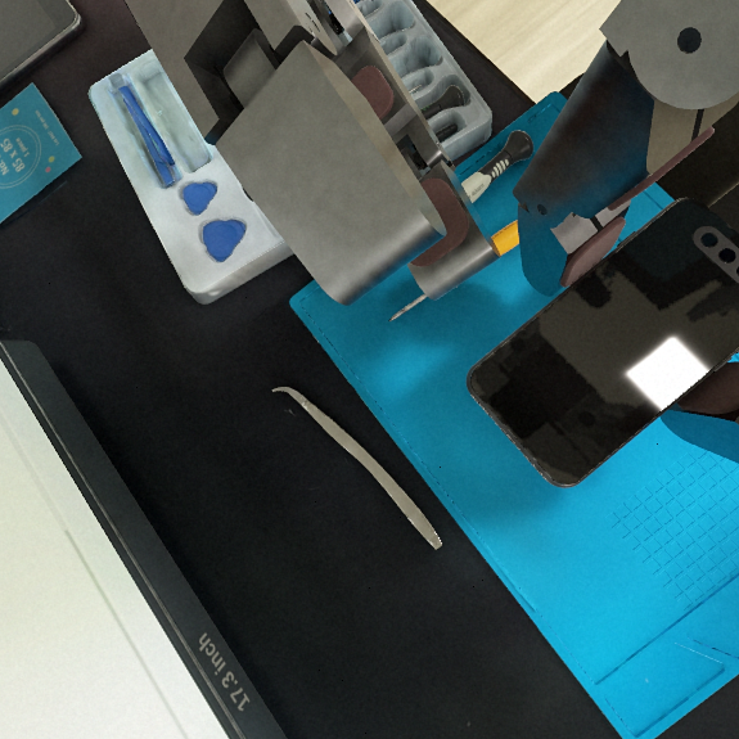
Query: depth from camera for the white screwdriver @ column 517, row 152
Give it in centimetres.
Result: 28 centimetres
Query: Distance of the blue card @ column 39, row 148 from the lens (centimetres)?
Result: 33 centimetres
Query: For this image, determine the depth of the blue strips @ column 163, row 169. Give it in centimetres.
Result: 30 centimetres
